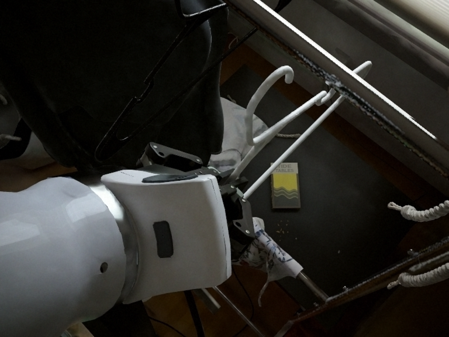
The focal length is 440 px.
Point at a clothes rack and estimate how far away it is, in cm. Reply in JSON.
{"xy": [357, 90], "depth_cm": 40.8}
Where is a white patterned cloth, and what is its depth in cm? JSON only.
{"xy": [268, 256], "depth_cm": 120.8}
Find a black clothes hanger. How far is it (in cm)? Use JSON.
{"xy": [103, 148], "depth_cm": 60.8}
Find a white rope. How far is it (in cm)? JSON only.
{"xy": [438, 273], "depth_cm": 45.4}
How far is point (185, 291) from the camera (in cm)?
30.0
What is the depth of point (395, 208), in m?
0.614
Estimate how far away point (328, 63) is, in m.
0.418
